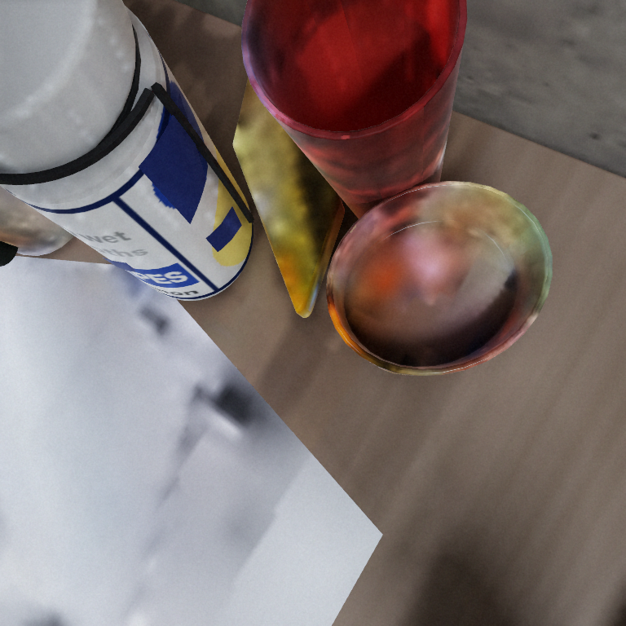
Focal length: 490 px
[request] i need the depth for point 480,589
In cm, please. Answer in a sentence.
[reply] Point 480,589 sits 25.8 centimetres from the camera.
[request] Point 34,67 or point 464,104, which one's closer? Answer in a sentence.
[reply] When point 464,104 and point 34,67 are compared by distance to the camera, the closer is point 34,67.
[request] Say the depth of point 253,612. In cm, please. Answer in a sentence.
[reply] In this image, the depth of point 253,612 is roughly 28.1 centimetres.
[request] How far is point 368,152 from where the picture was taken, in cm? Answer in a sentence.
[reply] Seen from the camera, point 368,152 lies at a depth of 17.1 centimetres.
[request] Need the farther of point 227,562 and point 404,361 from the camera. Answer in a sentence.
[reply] Measured from the camera, the farther of point 227,562 and point 404,361 is point 227,562.
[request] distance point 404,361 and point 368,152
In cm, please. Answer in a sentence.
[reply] The distance of point 404,361 from point 368,152 is about 9.9 centimetres.
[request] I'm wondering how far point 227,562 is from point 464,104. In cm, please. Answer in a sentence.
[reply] distance from point 464,104 to point 227,562 is roughly 31.6 centimetres
